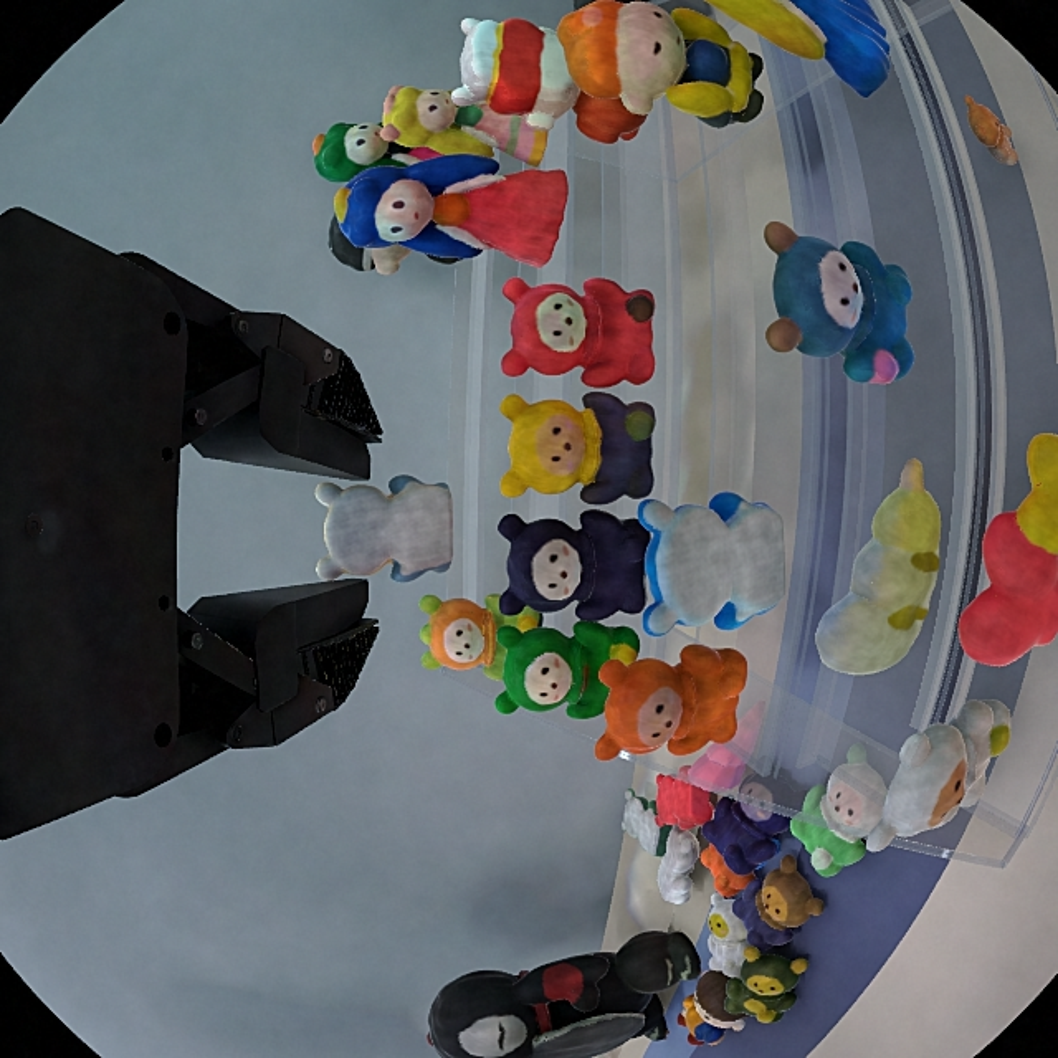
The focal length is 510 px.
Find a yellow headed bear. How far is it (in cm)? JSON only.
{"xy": [595, 448], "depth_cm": 17.3}
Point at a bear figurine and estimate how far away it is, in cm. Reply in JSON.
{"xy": [404, 516], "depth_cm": 18.9}
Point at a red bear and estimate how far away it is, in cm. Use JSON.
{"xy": [541, 336], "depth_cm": 16.6}
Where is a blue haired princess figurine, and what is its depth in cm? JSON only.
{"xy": [447, 212], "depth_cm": 18.0}
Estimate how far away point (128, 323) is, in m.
0.055
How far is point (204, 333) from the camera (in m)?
0.098
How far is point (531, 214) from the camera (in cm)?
18.5
